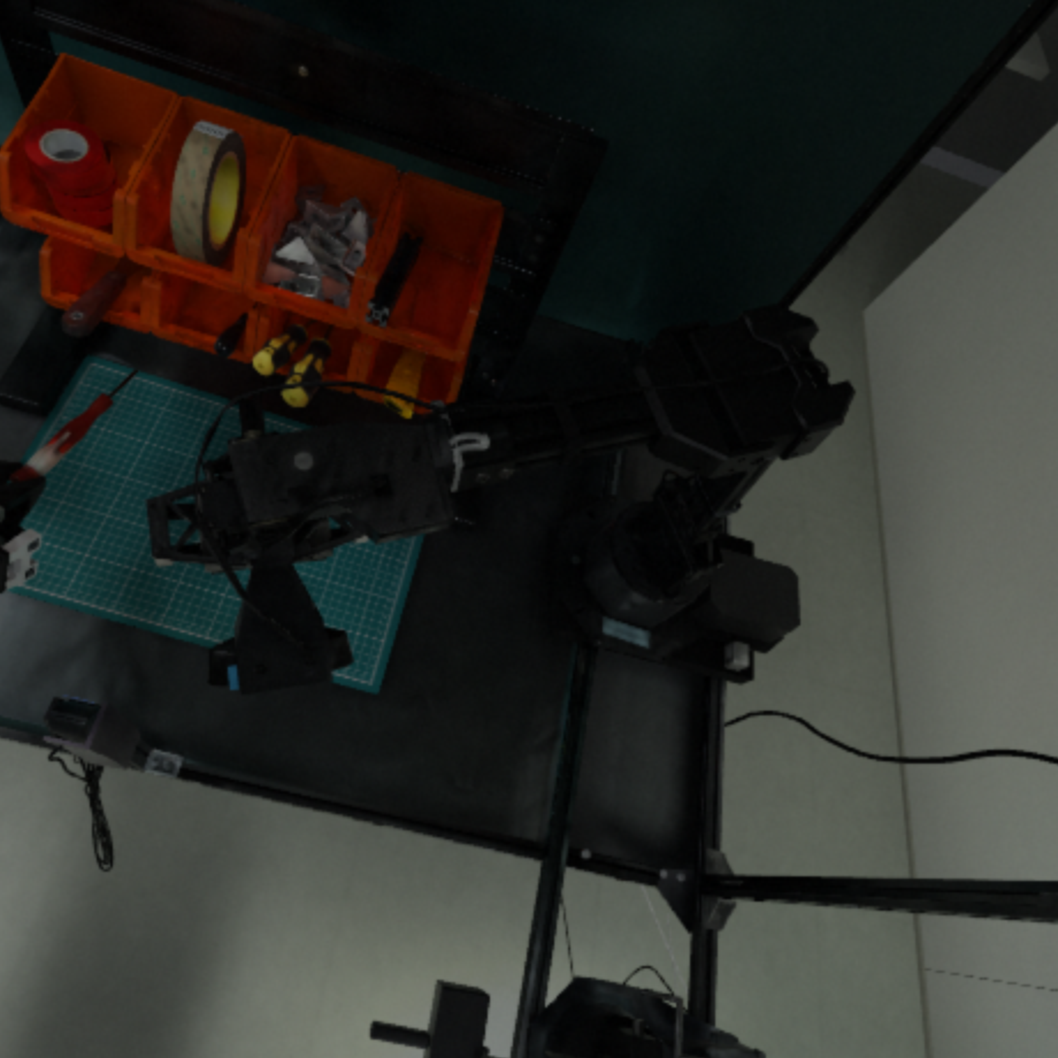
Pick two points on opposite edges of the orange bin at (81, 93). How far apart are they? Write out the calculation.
True size: about 16.5 cm
Edges: (50, 234), (107, 69)
Size in pixels = sqrt((107 - 50)^2 + (234 - 69)^2) = 175 px
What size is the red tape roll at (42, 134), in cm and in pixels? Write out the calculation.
True size: about 6.0 cm
Edges: (30, 164), (103, 145)
Size in pixels = sqrt((103 - 30)^2 + (164 - 145)^2) = 75 px
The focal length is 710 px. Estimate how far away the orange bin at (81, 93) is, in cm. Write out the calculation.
Depth = focal length * true size / size in pixels = 710 * 16.5 / 175 = 66.9 cm
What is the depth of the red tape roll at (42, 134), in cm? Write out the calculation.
Depth = focal length * true size / size in pixels = 710 * 6.0 / 75 = 56.8 cm
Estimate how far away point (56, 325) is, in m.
0.841
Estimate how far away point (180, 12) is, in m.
0.602
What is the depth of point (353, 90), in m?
0.634
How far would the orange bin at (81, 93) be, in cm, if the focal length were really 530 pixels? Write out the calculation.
Depth = focal length * true size / size in pixels = 530 * 16.5 / 175 = 50.0 cm
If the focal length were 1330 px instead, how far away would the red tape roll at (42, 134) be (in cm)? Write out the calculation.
Depth = focal length * true size / size in pixels = 1330 * 6.0 / 75 = 106.4 cm
